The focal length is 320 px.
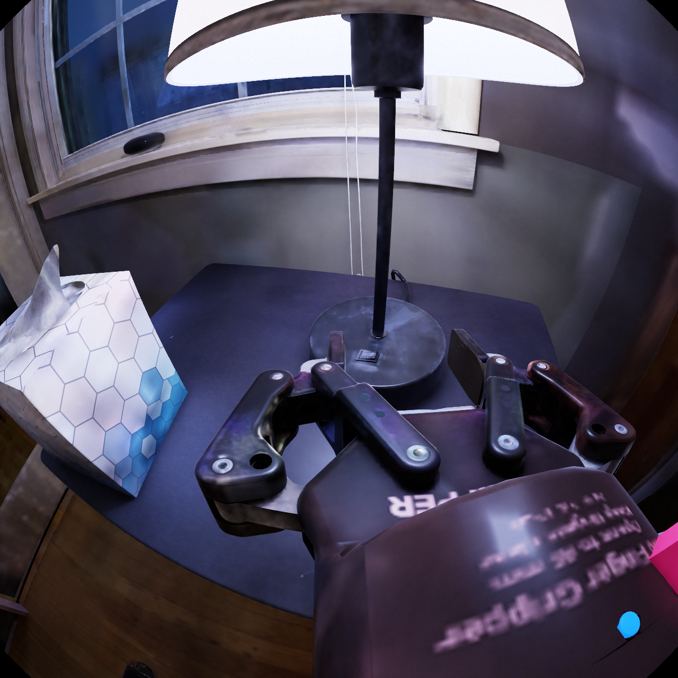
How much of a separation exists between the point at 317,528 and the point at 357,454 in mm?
25

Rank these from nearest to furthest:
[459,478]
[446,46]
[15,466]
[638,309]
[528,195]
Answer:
[459,478] → [446,46] → [528,195] → [638,309] → [15,466]

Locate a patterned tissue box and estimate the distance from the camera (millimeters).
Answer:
(101,404), 156 millimeters

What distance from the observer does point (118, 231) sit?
0.556 m

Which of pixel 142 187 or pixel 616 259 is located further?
pixel 142 187

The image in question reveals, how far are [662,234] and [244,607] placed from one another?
1.200m

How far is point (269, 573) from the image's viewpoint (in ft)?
0.498

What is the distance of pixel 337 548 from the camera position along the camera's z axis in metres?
0.054

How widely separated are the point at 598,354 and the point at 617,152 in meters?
0.419

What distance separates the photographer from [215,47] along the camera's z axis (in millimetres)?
134

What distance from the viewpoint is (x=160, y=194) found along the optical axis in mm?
485

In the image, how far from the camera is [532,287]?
47.1cm

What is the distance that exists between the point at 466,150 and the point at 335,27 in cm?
24.5

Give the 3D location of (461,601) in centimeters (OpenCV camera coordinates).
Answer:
(1.4, 3.1, 2.6)

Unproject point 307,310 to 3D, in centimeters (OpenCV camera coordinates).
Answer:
(-3.5, -3.1, 34.8)

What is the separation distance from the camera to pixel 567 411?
9.6 cm

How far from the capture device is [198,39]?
2.41 inches

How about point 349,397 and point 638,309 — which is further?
point 638,309
